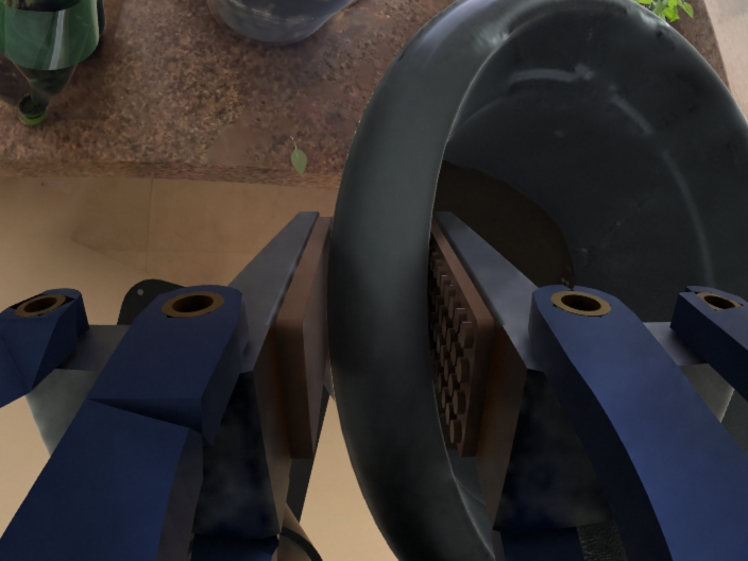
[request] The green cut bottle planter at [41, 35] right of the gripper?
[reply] No.
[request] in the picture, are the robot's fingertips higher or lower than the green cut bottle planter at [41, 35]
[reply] Lower.
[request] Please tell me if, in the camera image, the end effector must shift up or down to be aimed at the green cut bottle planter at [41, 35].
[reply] Up.
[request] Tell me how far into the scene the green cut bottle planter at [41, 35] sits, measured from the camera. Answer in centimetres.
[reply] 27 centimetres.
